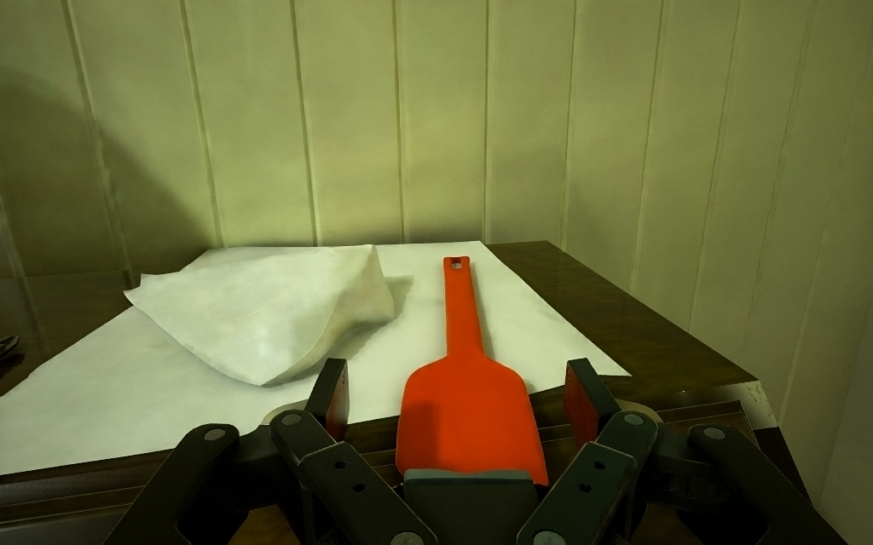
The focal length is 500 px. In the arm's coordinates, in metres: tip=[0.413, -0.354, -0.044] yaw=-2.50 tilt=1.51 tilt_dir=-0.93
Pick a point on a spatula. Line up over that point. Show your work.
Spatula: pixel (436, 418)
Where the gripper would land: (455, 428)
Error right in the image ≈ -0.007 m
Error up in the image ≈ 0.007 m
Image right, in the arm's axes = (cos(yaw), sin(yaw)) = (cos(-2.50), sin(-2.50)) = (-0.801, -0.598)
Image up, in the arm's axes = (-sin(yaw), cos(yaw)) = (0.598, -0.801)
Move = error right * image right + error up * image up = -0.007 * (-0.801, -0.598) + 0.007 * (0.598, -0.801) = (0.010, -0.001) m
Goal = tip + move = (0.413, -0.354) + (0.010, -0.001) = (0.423, -0.355) m
Distance to move = sqrt(0.010^2 + (-0.001)^2) = 0.010 m
Lined up to begin with (within 0.02 m)? 0.010 < 0.02, so yes
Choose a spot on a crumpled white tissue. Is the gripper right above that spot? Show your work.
Crumpled white tissue: pixel (217, 313)
Where the gripper would land: (455, 428)
Error right in the image ≈ -0.138 m
Error up in the image ≈ 0.107 m
Image right, in the arm's axes = (cos(yaw), sin(yaw)) = (cos(-2.50), sin(-2.50)) = (-0.801, -0.598)
Image up, in the arm's axes = (-sin(yaw), cos(yaw)) = (0.598, -0.801)
Move = error right * image right + error up * image up = -0.138 * (-0.801, -0.598) + 0.107 * (0.598, -0.801) = (0.175, -0.003) m
Goal = tip + move = (0.413, -0.354) + (0.175, -0.003) = (0.588, -0.357) m
Distance to move = sqrt(0.175^2 + (-0.003)^2) = 0.175 m
Lined up (within 0.02 m)? 0.175 >= 0.02, so no
